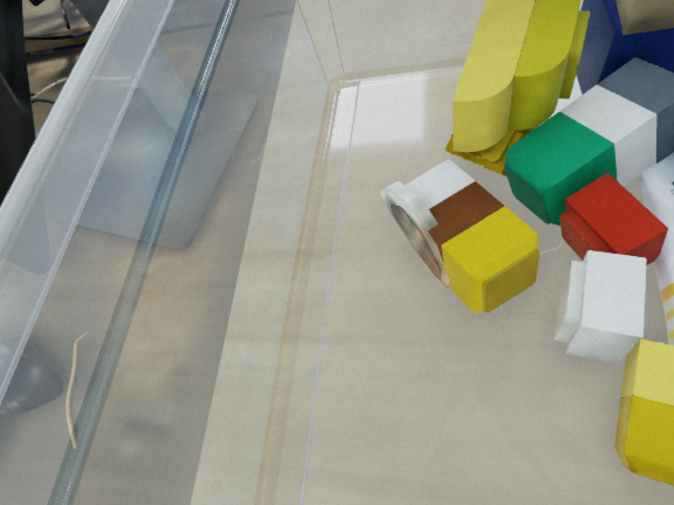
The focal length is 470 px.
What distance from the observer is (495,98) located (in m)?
0.20

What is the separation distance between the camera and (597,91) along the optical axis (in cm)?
21.7

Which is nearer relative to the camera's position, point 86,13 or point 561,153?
point 561,153

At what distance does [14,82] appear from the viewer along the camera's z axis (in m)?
0.38

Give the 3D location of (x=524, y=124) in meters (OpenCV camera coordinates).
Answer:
(0.085, -0.058, 0.219)

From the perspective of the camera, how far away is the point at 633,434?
0.16 meters

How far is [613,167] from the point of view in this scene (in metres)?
0.21

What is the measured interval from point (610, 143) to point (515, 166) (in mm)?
37

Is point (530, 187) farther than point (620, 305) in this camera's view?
Yes

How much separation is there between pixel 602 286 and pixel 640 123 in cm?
7.3

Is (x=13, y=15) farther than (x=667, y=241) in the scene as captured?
Yes

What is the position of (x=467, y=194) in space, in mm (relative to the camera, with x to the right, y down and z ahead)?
(57, -25, 210)

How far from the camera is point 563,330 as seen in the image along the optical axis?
18.9 cm

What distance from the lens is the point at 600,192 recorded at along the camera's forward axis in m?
0.20

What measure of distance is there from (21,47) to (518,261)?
1.536ft

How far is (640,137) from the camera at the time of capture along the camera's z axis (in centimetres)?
20.4

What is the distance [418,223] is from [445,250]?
0.02 m
